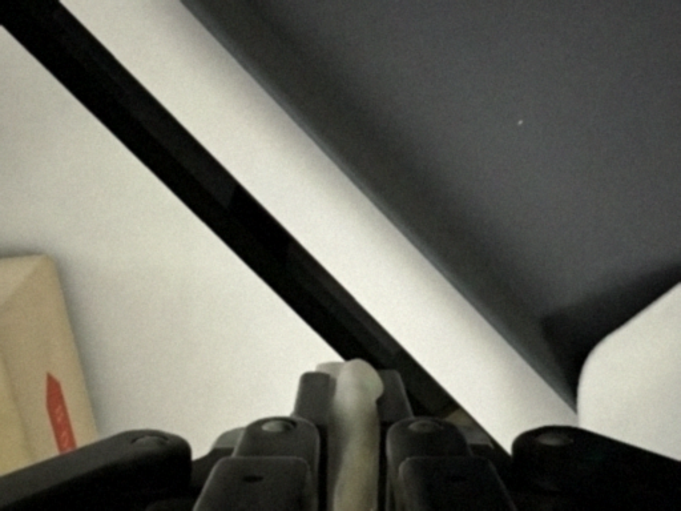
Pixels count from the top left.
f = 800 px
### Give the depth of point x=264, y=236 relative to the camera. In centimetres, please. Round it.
~78 cm

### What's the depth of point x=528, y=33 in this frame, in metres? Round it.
~0.26 m

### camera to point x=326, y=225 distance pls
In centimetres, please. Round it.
~29 cm

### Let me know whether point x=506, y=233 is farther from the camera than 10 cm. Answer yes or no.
Yes

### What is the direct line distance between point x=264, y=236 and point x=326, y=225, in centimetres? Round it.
~49 cm

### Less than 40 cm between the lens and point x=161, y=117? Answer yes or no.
No

